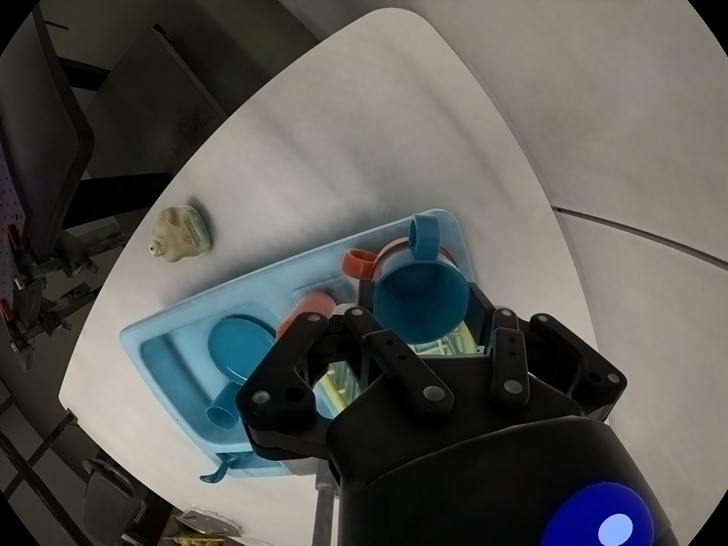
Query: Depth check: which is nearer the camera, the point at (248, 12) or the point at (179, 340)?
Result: point at (179, 340)
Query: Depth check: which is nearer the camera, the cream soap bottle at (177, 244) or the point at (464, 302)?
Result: point at (464, 302)
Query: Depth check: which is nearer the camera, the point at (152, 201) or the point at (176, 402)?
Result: point at (176, 402)
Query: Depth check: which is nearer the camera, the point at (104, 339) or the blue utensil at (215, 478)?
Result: blue utensil at (215, 478)
